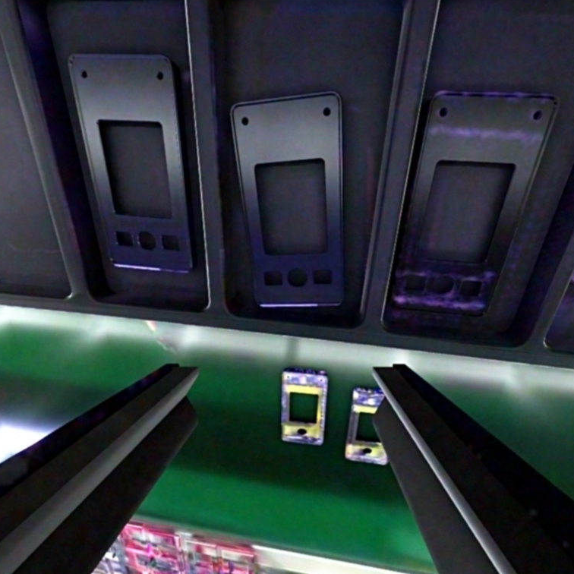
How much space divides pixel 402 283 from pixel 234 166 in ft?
0.356

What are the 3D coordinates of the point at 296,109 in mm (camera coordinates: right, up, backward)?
(6, 82, -95)

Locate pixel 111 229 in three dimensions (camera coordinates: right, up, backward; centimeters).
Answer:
(-9.7, 3.6, -13.9)

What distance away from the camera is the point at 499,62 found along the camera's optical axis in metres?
0.077

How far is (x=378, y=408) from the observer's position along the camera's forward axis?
0.081 metres

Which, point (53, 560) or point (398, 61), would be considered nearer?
point (53, 560)

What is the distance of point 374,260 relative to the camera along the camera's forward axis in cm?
10.8

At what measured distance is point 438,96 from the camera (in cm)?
8.2

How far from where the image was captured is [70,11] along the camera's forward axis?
104mm

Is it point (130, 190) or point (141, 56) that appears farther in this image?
point (130, 190)

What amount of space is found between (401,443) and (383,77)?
139mm

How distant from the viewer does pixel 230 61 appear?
9.8cm

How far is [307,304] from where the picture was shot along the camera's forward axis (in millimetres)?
131

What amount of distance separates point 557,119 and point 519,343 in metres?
0.107

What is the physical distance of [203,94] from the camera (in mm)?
95

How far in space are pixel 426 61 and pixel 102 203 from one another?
0.171 meters

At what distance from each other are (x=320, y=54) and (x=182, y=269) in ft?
0.420

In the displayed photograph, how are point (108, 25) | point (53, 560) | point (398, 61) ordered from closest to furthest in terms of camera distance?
point (53, 560)
point (398, 61)
point (108, 25)

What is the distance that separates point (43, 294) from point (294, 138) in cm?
18.2

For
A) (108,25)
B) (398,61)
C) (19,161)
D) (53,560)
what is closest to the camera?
(53,560)

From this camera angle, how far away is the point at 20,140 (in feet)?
0.443

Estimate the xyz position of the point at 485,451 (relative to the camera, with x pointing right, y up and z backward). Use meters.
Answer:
(0.037, -0.029, -0.041)

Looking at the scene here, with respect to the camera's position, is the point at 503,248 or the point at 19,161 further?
the point at 19,161
